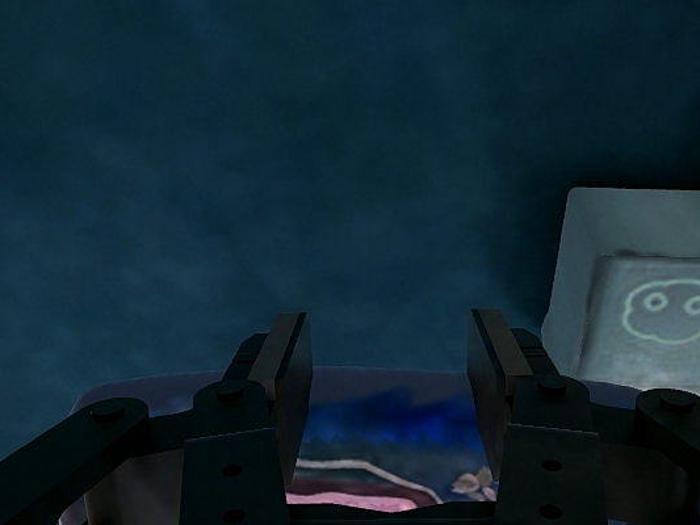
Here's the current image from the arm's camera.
**What's the depth to the spot at (244, 151)? A rough figure will do. Reply in plain English.**
It's about 25 cm away.

**What's the spatial distance between the spot at (460, 327) and the spot at (177, 399)? A rough figure will do. Reply in plain English.**
I'd say 16 cm.

**How far does the camera sit from the spot at (460, 239)? A rough figure will do. Reply in plain English.**
Its depth is about 27 cm.

